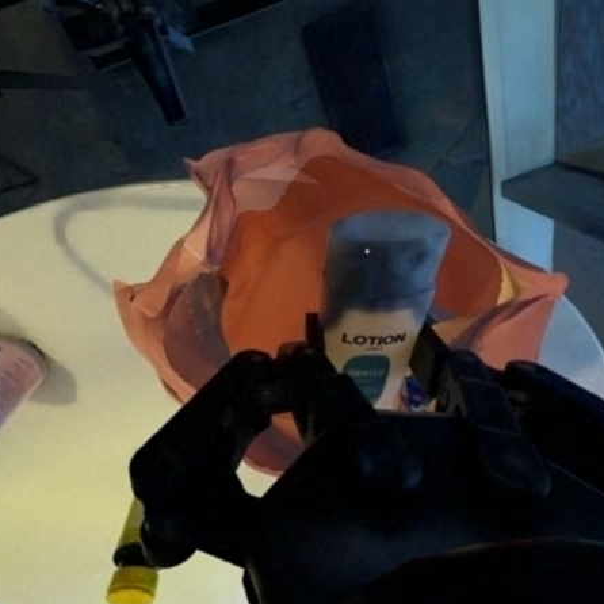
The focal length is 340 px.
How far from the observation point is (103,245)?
236mm

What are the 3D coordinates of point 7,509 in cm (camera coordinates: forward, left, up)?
(39.0, 34.5, -24.4)

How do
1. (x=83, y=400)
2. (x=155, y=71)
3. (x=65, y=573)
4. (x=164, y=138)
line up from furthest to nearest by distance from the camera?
1. (x=164, y=138)
2. (x=65, y=573)
3. (x=83, y=400)
4. (x=155, y=71)

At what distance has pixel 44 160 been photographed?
1.146 meters

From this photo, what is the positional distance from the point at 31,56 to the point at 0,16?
10.4 cm

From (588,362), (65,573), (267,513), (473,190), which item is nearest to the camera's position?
(267,513)

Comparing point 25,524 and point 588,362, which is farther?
point 25,524

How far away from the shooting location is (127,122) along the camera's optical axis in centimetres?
110.7

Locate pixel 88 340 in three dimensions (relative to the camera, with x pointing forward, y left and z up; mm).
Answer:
(276, 176, -32)

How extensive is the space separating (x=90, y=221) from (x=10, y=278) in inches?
3.17

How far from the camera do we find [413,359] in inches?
6.11

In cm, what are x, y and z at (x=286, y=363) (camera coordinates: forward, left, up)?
(12.5, 0.6, -2.3)

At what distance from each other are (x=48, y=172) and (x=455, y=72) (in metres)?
1.404

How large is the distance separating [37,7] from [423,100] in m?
1.174

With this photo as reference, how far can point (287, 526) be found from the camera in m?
0.064

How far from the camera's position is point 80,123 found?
109.9cm

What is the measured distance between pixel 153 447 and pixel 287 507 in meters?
0.033

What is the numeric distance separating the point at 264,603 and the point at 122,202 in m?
0.232

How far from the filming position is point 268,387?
0.379ft

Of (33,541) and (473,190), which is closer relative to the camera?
(33,541)

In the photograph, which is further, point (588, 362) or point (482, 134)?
point (482, 134)

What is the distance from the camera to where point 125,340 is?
279 mm

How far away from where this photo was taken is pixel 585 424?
0.321 ft
